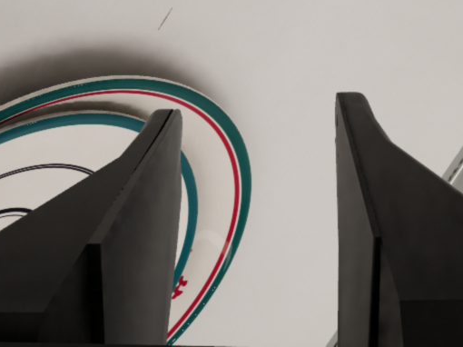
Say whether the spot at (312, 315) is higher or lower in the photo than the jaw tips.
Lower.

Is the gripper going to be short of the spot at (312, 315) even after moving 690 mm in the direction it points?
No.

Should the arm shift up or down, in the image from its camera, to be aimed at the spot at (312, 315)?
Down.

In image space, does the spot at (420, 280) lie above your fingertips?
No.

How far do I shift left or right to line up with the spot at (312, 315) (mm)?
26 mm to the right.

